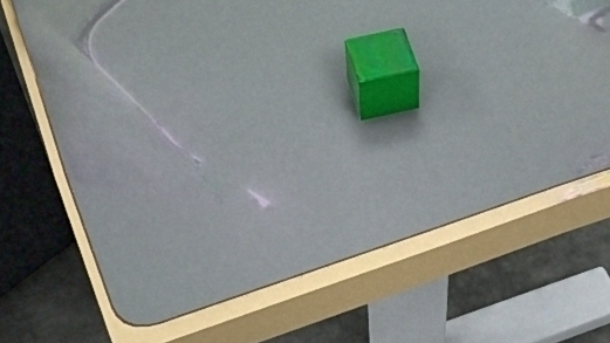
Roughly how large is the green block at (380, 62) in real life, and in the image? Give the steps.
True size: about 5.4 cm
Opposite edges: (374, 34), (391, 113)
Size in pixels = sqrt((391 - 374)^2 + (113 - 34)^2) = 81 px
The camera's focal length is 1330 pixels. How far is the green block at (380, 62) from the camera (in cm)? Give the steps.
Depth = focal length * true size / size in pixels = 1330 * 5.4 / 81 = 88.7 cm
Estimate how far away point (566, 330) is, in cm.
164.9
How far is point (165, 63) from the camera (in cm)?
92.3
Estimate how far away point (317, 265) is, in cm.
82.8
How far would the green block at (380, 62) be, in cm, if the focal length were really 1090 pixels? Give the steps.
Depth = focal length * true size / size in pixels = 1090 * 5.4 / 81 = 72.7 cm
